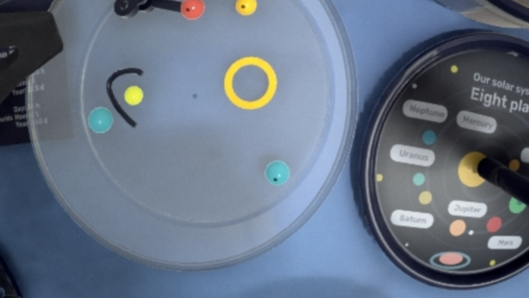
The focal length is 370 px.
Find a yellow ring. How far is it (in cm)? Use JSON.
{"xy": [260, 63], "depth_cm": 13.8}
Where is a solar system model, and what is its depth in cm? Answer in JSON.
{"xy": [450, 138], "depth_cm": 15.5}
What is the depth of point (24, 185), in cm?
15.1
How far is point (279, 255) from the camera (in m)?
0.170
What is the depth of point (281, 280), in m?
0.175
